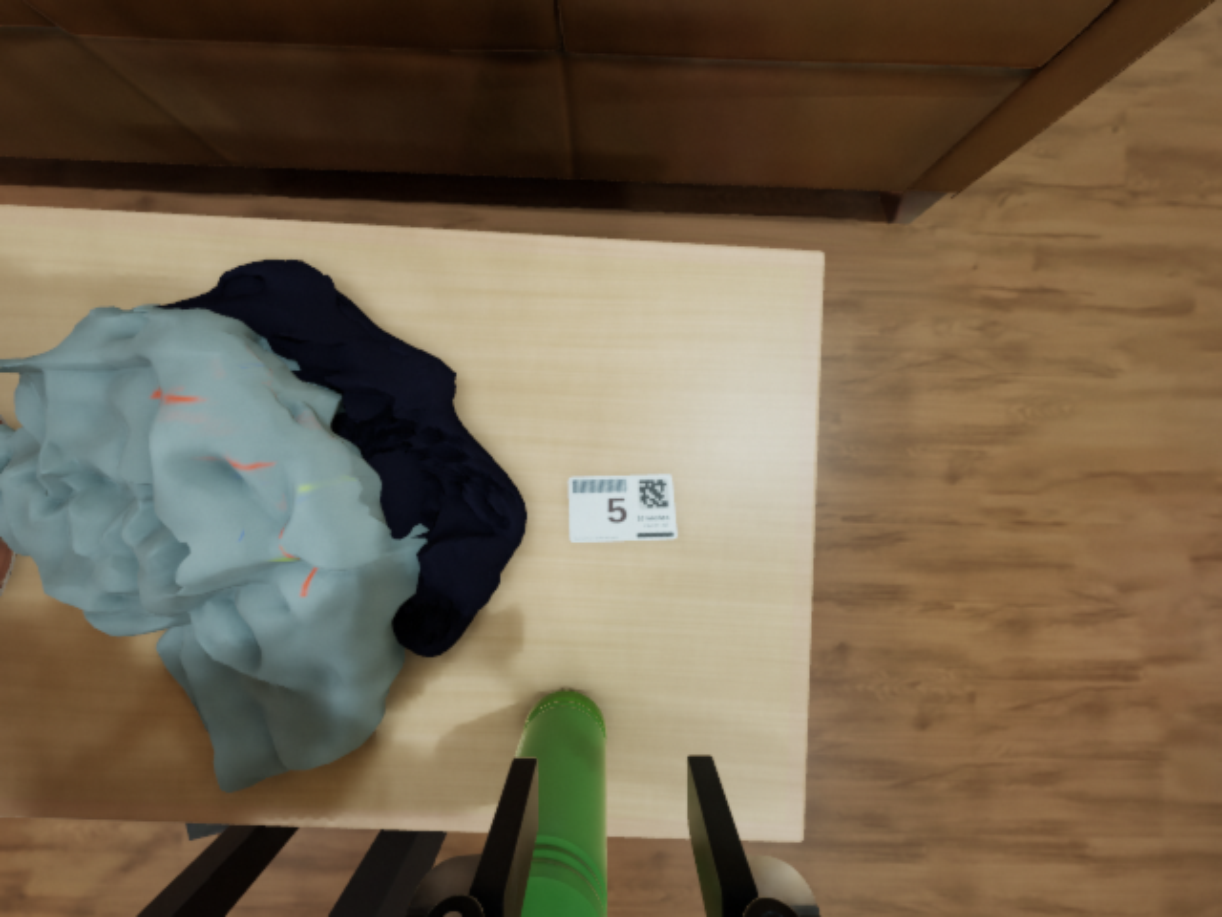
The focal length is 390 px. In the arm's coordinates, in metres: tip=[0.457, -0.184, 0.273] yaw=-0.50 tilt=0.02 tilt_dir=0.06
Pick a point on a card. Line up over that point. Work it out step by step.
Card: at (629, 520)
Going straight down, the gripper lands at: (607, 579)
Error right in the image ≈ 0.018 m
Error up in the image ≈ 0.049 m
Image right, in the arm's axes = (cos(yaw), sin(yaw)) = (cos(-0.50), sin(-0.50)) = (0.878, -0.479)
Image up, in the arm's axes = (-sin(yaw), cos(yaw)) = (0.479, 0.878)
Move = error right × image right + error up × image up = 0.018 × (0.878, -0.479) + 0.049 × (0.479, 0.878) = (0.039, 0.034) m
Goal = tip + move = (0.457, -0.184) + (0.039, 0.034) = (0.496, -0.150) m
Length of the move = √(0.039² + 0.034²) = 0.052 m
Lined up before the move (within 0.02 m)? 0.052 ≥ 0.02, so no
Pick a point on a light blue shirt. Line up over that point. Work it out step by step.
Light blue shirt: at (132, 526)
Going straight down, the gripper lands at: (607, 579)
Error right in the image ≈ -0.264 m
Error up in the image ≈ 0.061 m
Image right, in the arm's axes = (cos(yaw), sin(yaw)) = (cos(-0.50), sin(-0.50)) = (0.878, -0.479)
Image up, in the arm's axes = (-sin(yaw), cos(yaw)) = (0.479, 0.878)
Move = error right × image right + error up × image up = -0.264 × (0.878, -0.479) + 0.061 × (0.479, 0.878) = (-0.203, 0.180) m
Goal = tip + move = (0.457, -0.184) + (-0.203, 0.180) = (0.254, -0.004) m
Length of the move = √((-0.203)² + 0.180²) = 0.271 m
Lined up before the move (within 0.02 m)? 0.271 ≥ 0.02, so no
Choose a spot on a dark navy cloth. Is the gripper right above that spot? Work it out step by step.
Dark navy cloth: at (422, 390)
Going straight down, the gripper lands at: (607, 579)
Error right in the image ≈ -0.139 m
Error up in the image ≈ 0.151 m
Image right, in the arm's axes = (cos(yaw), sin(yaw)) = (cos(-0.50), sin(-0.50)) = (0.878, -0.479)
Image up, in the arm's axes = (-sin(yaw), cos(yaw)) = (0.479, 0.878)
Move = error right × image right + error up × image up = -0.139 × (0.878, -0.479) + 0.151 × (0.479, 0.878) = (-0.050, 0.199) m
Goal = tip + move = (0.457, -0.184) + (-0.050, 0.199) = (0.407, 0.015) m
Length of the move = √((-0.050)² + 0.199²) = 0.205 m
Lined up (within 0.02 m)? 0.205 ≥ 0.02, so no
